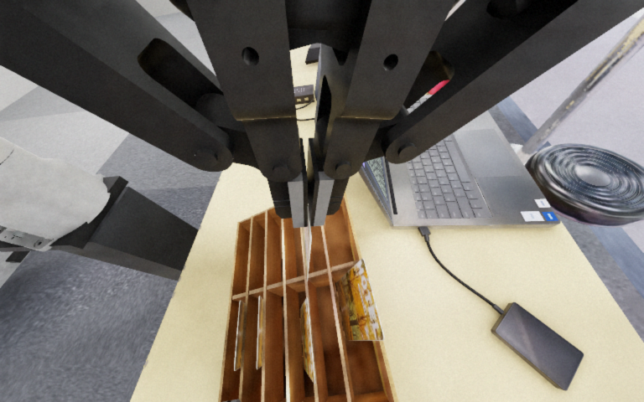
[request] The spot at pixel (211, 276) — depth?
[reply] Roughly 32.6 cm.
[request] At what distance from the camera does the spot at pixel (590, 397) appear?
[reply] Roughly 20.4 cm.
[request] What distance separates the small black adapter at (548, 356) from the camera?
[reply] Roughly 21.6 cm.
[request] How much distance separates the camera from the card at (352, 307)?
[reply] Roughly 17.6 cm.
[request] Does the spot at pixel (347, 272) sit beyond the 8 cm mark from the camera? (Y/N)
[reply] Y.
[request] how much deeper in the frame is the spot at pixel (43, 160) than the spot at pixel (178, 368)
[reply] Roughly 10.1 cm.
[request] Guess how far the spot at pixel (494, 225) is from the lens.
[reply] Roughly 29.8 cm.
[request] From the camera, how far is the spot at pixel (12, 353)?
[reply] Roughly 101.2 cm.
